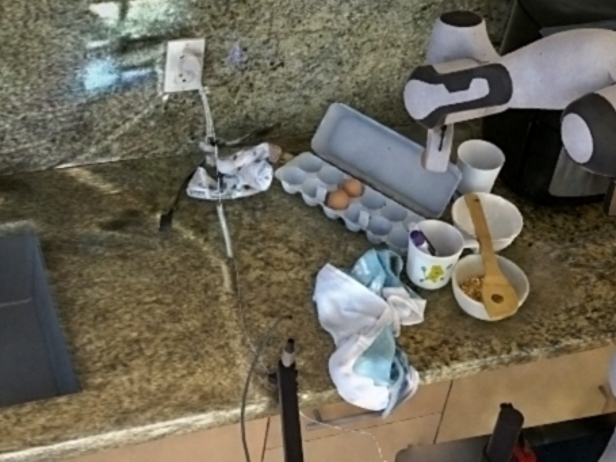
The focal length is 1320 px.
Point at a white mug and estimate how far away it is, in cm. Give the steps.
Pixel: (421, 273)
Edges: (407, 276), (457, 229)
Size in pixels = √((457 - 407)² + (276 - 229)²) = 69 px
Real size ≈ 11.8 cm
Depth = focal length · real size / size in pixels = 1320 · 11.8 / 69 = 225.7 cm
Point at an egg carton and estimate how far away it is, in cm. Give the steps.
Pixel: (343, 132)
Edges: (311, 144), (438, 218)
Size in pixels = √((438 - 311)² + (218 - 144)²) = 147 px
Real size ≈ 28.6 cm
Depth = focal length · real size / size in pixels = 1320 · 28.6 / 147 = 256.8 cm
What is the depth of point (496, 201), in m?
2.40
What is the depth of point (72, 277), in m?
2.21
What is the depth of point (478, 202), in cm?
237.0
